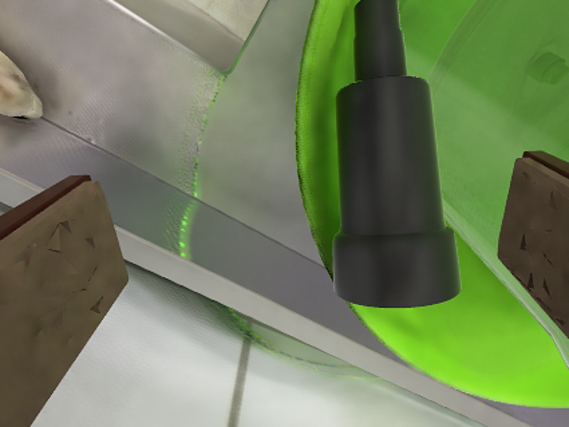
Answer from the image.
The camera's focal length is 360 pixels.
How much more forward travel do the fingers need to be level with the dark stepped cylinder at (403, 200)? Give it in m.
0.05 metres.
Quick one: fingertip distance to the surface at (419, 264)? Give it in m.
0.06 metres.
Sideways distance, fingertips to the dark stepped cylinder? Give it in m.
Right 0.03 metres.
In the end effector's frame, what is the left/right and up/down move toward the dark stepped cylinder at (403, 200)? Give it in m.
Right 0.03 metres, down 0.02 metres.
